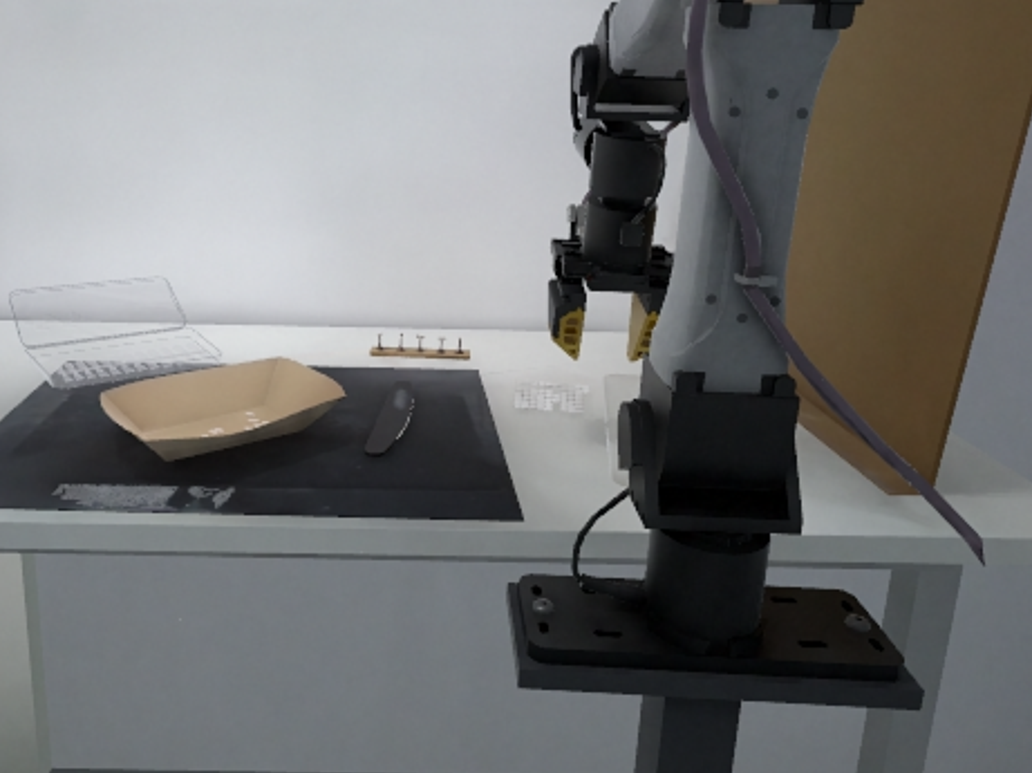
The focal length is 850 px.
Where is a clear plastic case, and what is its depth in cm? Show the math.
Position in the image: (142, 328)
Edges: (20, 341), (187, 320)
Apparent size = sqrt((187 - 20)**2 + (341 - 320)**2) = 168 px
Physical size ~ 19.1 cm
Depth = focal length * physical size / apparent size = 850 * 19.1 / 168 = 96.6 cm
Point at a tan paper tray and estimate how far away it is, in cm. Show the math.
Position in the image: (160, 404)
Edges: (123, 427), (335, 380)
Apparent size = sqrt((335 - 123)**2 + (427 - 380)**2) = 217 px
Physical size ~ 18.6 cm
Depth = focal length * physical size / apparent size = 850 * 18.6 / 217 = 72.9 cm
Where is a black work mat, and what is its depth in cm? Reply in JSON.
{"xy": [471, 467], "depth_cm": 70.7}
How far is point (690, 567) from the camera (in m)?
0.45
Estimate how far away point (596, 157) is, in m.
0.68
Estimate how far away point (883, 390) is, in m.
0.75
